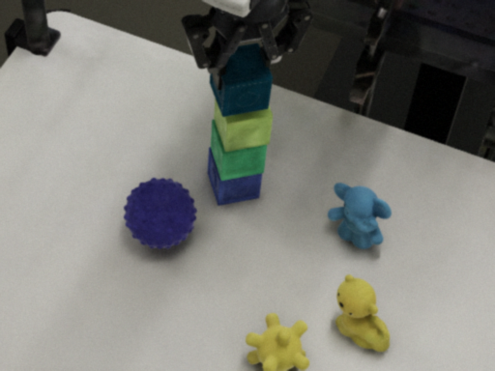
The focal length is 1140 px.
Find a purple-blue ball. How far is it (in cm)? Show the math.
Position in the image: (165, 211)
Edge pixels: (125, 213), (196, 213)
Apparent size = 196 − 125 = 71 px
Real size ≈ 8.2 cm
Depth = focal length × real size ÷ apparent size = 1140 × 8.2 ÷ 71 = 131.7 cm
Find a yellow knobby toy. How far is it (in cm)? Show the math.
Position in the image: (275, 351)
Edge pixels: (246, 343), (300, 340)
Apparent size = √((300 − 246)² + (343 − 340)²) = 54 px
Real size ≈ 6.0 cm
Depth = focal length × real size ÷ apparent size = 1140 × 6.0 ÷ 54 = 126.7 cm
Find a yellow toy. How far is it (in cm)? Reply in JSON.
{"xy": [364, 322], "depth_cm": 127.7}
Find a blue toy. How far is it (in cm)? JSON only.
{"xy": [355, 210], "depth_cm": 132.5}
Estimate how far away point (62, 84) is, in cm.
151.3
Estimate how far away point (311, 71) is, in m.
2.555
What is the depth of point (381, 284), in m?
1.356
